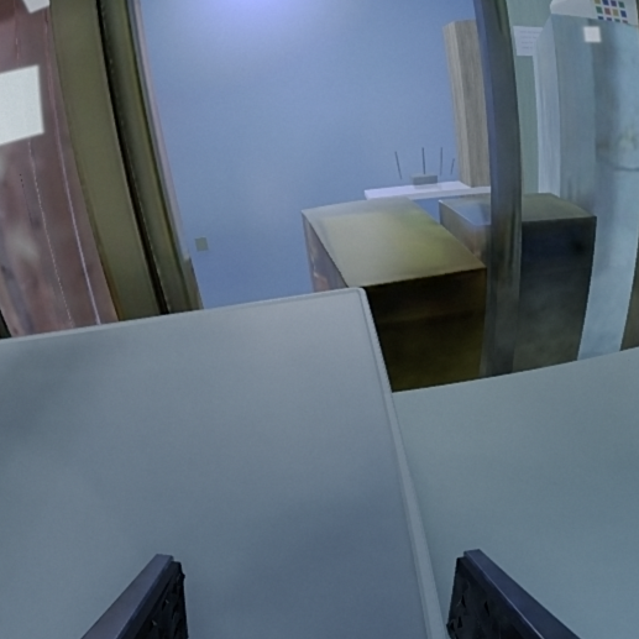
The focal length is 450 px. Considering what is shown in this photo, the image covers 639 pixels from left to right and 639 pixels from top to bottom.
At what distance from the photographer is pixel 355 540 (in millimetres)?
115

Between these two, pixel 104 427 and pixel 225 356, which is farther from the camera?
pixel 225 356

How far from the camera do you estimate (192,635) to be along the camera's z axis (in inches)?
3.60

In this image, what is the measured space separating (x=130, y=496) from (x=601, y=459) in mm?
205

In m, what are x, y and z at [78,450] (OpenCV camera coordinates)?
(-0.100, 0.056, 0.163)

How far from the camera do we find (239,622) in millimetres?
95

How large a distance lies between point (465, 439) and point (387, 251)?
0.326 m

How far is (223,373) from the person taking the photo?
0.666 ft

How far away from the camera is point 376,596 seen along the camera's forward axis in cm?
9.8

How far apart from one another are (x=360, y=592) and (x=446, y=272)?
379 mm

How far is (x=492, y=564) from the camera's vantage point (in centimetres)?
8.0

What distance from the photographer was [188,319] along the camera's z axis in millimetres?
262

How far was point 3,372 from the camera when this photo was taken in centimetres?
23.2

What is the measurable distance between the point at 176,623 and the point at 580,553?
150mm

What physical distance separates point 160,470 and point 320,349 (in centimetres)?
9.4

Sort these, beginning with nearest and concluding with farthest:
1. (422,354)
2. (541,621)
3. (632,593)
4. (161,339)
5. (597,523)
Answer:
(541,621)
(632,593)
(597,523)
(161,339)
(422,354)

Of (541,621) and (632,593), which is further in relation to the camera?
(632,593)

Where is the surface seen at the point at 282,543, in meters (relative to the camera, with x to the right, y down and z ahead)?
(-0.010, 0.065, 0.117)

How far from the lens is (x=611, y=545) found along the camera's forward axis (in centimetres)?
13.8

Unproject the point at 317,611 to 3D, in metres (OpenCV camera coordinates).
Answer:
(0.000, 0.074, 0.096)

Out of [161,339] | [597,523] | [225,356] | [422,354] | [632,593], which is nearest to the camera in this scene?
[632,593]

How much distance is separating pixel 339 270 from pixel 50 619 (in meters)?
0.432

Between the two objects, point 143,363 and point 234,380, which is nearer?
point 234,380
